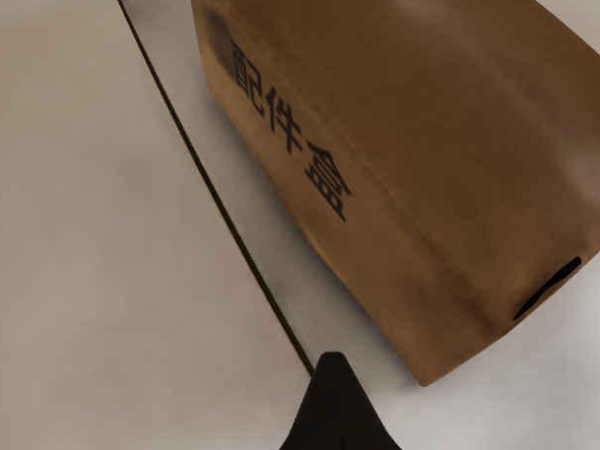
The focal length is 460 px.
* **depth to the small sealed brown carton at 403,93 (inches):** 5
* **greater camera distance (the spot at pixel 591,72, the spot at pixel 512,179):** spot at pixel 591,72
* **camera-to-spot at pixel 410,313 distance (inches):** 5
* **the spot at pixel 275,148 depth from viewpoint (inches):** 6
